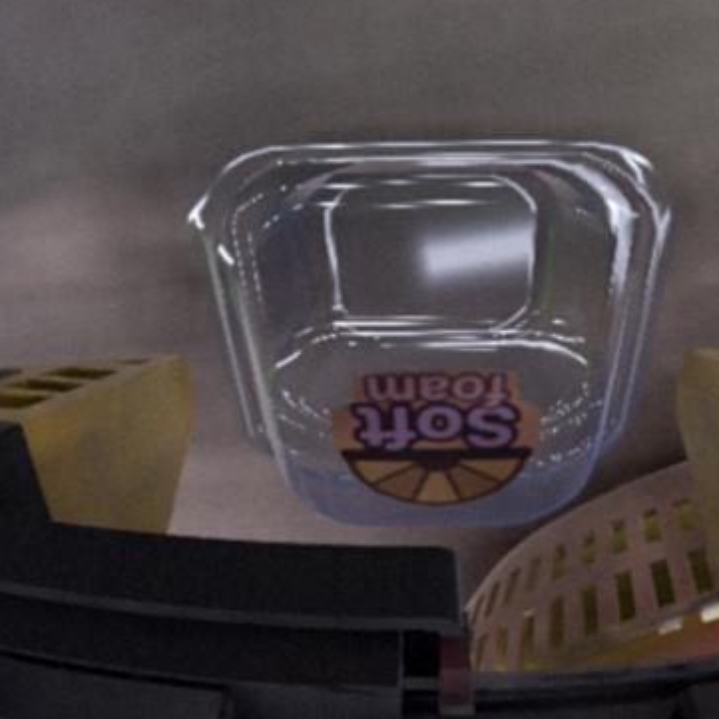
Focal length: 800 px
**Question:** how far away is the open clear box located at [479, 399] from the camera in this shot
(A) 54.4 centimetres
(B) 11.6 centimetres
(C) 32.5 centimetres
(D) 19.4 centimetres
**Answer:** B

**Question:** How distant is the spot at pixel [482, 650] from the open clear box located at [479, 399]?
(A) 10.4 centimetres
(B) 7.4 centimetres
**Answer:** A

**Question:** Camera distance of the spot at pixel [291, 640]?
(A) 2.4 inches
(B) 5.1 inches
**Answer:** A

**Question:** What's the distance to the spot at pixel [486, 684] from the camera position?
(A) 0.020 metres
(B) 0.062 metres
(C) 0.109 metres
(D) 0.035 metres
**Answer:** B

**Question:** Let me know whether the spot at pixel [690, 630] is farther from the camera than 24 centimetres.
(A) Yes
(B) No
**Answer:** B

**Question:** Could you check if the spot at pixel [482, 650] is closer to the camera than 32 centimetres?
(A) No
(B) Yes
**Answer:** B

